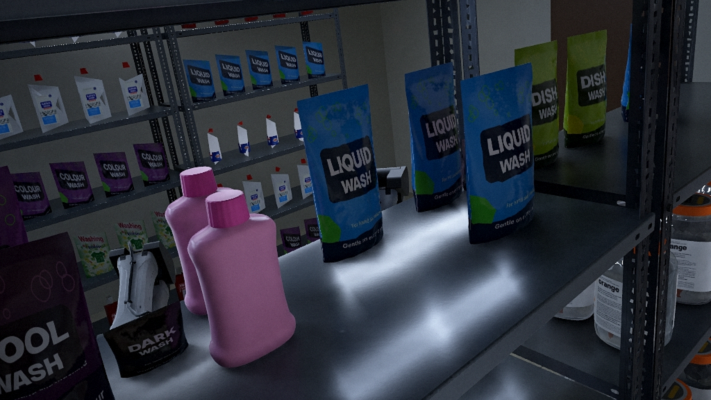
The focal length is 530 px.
Q: Which one is deeper in the image, the pink bottle at pixel (230, 271) or pixel (43, 343)?
A: The pink bottle at pixel (230, 271) sits farther back.
Q: The small dark packet at pixel (135, 352) and pixel (543, 144): distance? Roughly is fine.
A: Roughly 0.82m.
Q: Give me the range from the camera to the pouch at pixel (435, 91). Roughly is fine.
A: It's 0.91m away.
Q: How much farther from the viewer is pixel (563, 371) than the small dark packet at pixel (135, 352)? Roughly is fine.
A: 0.53m farther.
Q: Report the depth value at pixel (676, 30). Roughly is fine.
A: Approximately 0.76m.
Q: distance from camera to pixel (543, 144)? Roughly is fine.
A: Somewhere near 1.05m.
Q: I'd like the distance from the camera to pixel (265, 339). Roughly is fine.
A: Pixel (265, 339) sits about 0.57m away.
Q: How much distance separates the camera from pixel (186, 239)? Roughly is fine.
A: Looks like 0.64m.
